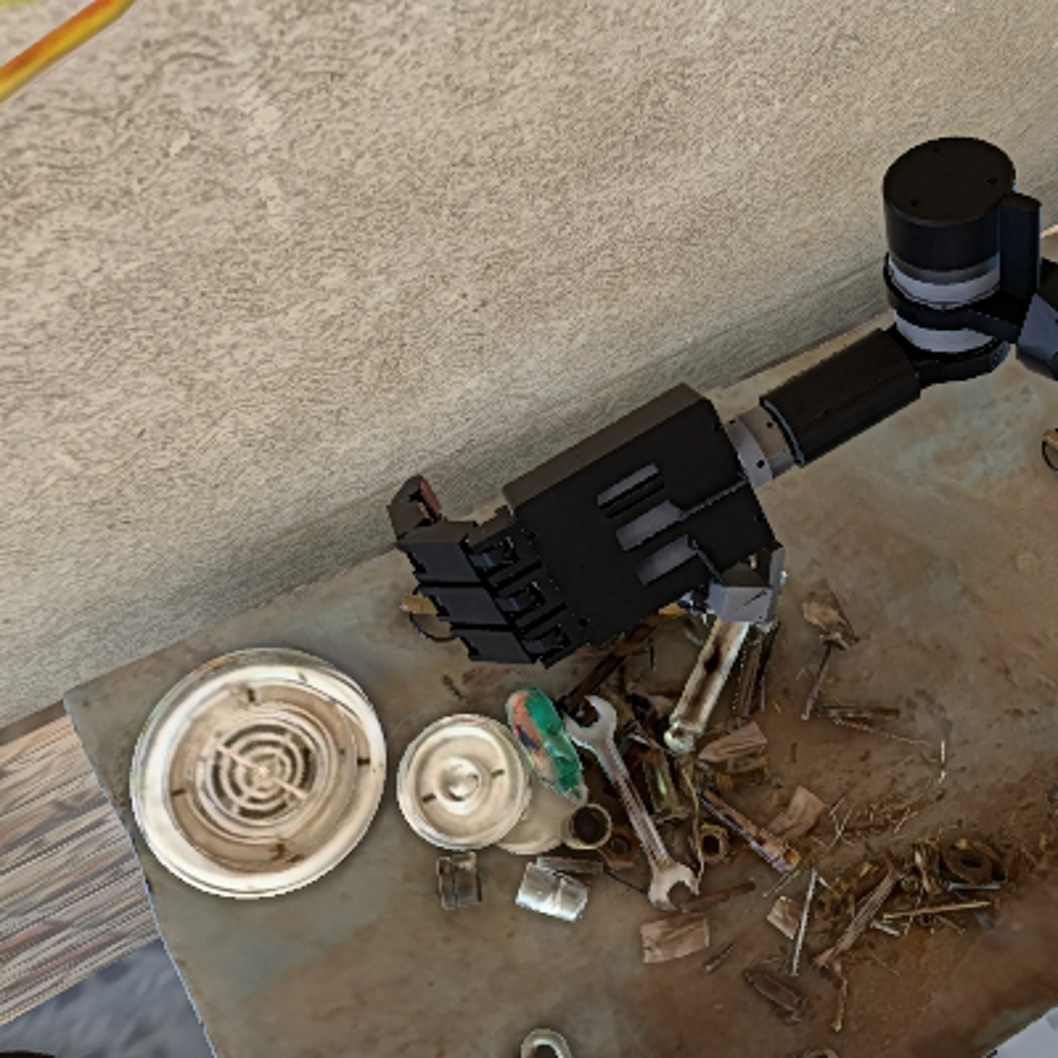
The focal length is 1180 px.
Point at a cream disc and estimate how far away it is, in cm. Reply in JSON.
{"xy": [466, 776], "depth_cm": 80.8}
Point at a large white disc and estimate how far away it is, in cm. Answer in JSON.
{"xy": [271, 794], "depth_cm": 79.8}
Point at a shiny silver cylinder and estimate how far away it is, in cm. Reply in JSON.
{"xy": [540, 890], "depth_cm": 77.4}
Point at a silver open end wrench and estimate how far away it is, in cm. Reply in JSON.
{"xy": [662, 874], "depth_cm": 80.7}
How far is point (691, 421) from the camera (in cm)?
67.5
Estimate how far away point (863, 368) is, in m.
0.694
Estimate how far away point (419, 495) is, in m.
0.774
